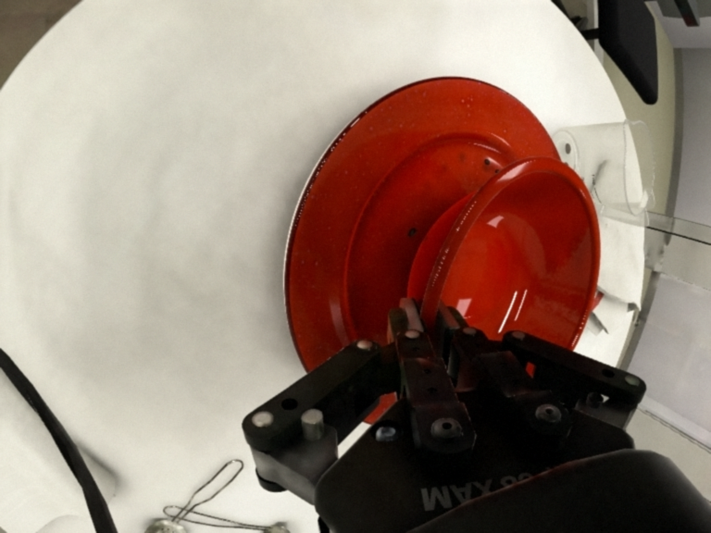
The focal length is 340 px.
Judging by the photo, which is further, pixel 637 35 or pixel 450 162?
pixel 637 35

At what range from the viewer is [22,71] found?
0.10 meters

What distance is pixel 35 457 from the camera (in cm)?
13.0

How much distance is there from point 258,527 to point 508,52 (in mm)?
490

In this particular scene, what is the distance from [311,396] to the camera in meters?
0.09

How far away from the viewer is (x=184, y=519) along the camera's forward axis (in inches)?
8.72

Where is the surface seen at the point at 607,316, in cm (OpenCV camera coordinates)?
(31.0, 6.2, 34.1)

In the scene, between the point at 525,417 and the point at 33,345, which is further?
the point at 33,345

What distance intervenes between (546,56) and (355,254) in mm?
266

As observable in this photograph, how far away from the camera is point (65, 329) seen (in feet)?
0.51

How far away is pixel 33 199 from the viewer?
5.15 inches

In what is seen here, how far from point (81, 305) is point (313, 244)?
146mm

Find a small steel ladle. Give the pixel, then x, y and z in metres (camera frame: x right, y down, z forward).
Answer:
[282, 529], at (-0.071, 0.256, 0.261)

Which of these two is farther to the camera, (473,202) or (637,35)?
(637,35)

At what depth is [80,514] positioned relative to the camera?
15.2cm

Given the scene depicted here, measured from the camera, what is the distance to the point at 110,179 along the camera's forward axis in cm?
15.0

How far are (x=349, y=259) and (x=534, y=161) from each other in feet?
0.38

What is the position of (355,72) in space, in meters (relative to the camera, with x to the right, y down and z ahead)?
(0.000, -0.119, 0.189)
